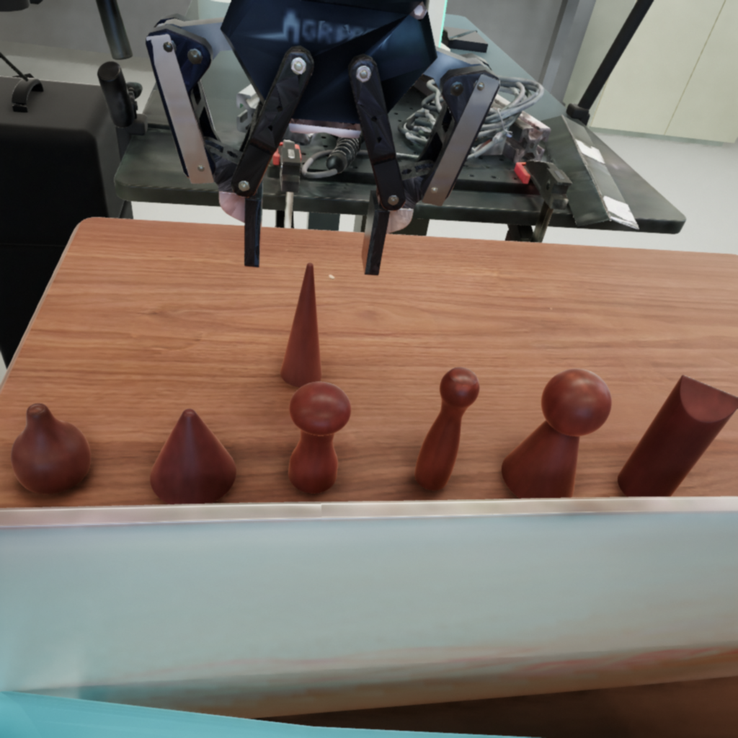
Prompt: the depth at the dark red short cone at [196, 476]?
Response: 26.8 cm.

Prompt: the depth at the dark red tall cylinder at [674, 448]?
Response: 28.4 cm.

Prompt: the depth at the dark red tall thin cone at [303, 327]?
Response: 32.3 cm.

